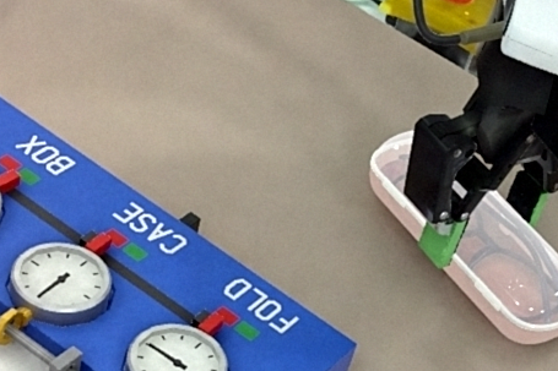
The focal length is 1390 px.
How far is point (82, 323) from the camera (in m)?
0.66
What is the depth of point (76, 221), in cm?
69.9
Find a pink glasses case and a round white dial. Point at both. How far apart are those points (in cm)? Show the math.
Pink glasses case: at (534, 307), depth ≈ 76.8 cm
Round white dial: at (81, 277), depth ≈ 66.7 cm
Offset across the image ≈ 22.3 cm
Depth offset = 76.8 − 66.7 = 10.1 cm
Distance = √(offset across the image² + depth offset²) = √(22.3² + 10.1²) = 24.5 cm
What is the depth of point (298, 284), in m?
0.78
